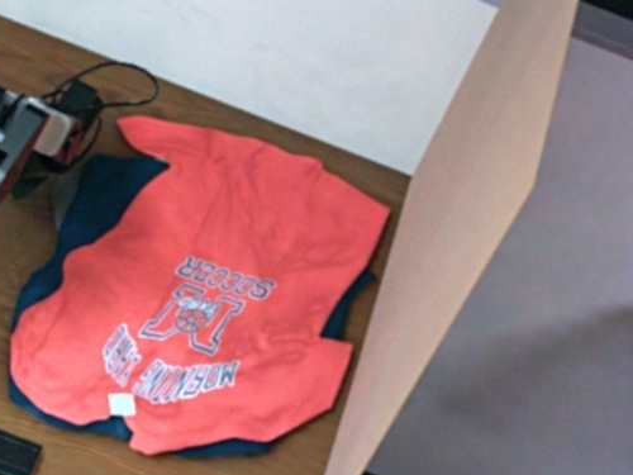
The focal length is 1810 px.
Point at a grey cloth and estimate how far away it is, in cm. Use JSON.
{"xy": [63, 193], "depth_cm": 260.6}
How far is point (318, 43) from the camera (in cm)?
266.8
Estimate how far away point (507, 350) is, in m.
3.03
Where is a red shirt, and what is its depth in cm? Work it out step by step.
Position in the image: (222, 335)
Edges: (83, 247), (350, 353)
Apparent size = √((350 − 83)² + (353 − 247)²) = 287 px
Physical size ≈ 40.3 cm
Depth = focal length × physical size ÷ apparent size = 1810 × 40.3 ÷ 287 = 254.2 cm
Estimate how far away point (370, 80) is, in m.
2.69
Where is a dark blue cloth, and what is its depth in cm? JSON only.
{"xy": [95, 194], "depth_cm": 260.3}
